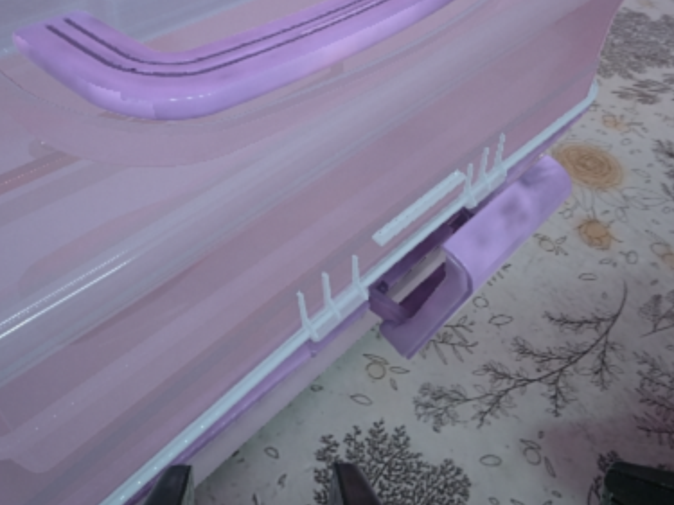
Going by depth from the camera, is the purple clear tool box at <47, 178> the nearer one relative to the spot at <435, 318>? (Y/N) Y
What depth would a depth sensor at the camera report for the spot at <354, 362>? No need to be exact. 21 cm
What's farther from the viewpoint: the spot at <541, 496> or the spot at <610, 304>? the spot at <610, 304>
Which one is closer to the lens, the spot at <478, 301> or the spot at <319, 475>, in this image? the spot at <319, 475>
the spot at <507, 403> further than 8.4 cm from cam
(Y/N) Y
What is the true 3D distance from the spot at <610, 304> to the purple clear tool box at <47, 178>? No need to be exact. 24 cm
